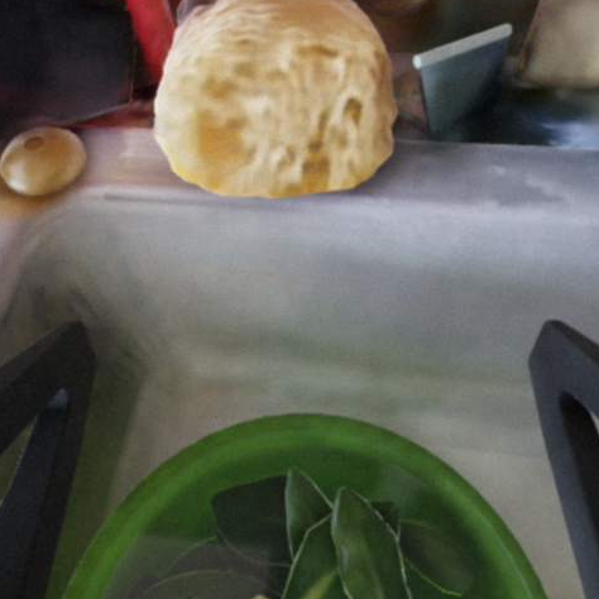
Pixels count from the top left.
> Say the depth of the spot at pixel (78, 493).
about 246 millimetres
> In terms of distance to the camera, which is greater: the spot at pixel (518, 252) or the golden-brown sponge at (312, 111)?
the spot at pixel (518, 252)
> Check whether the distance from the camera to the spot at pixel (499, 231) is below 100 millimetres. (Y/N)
N
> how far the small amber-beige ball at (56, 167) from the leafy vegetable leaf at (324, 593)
about 194 millimetres
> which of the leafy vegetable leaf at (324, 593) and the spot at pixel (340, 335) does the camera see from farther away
the spot at pixel (340, 335)
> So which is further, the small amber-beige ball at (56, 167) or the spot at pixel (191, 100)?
the small amber-beige ball at (56, 167)
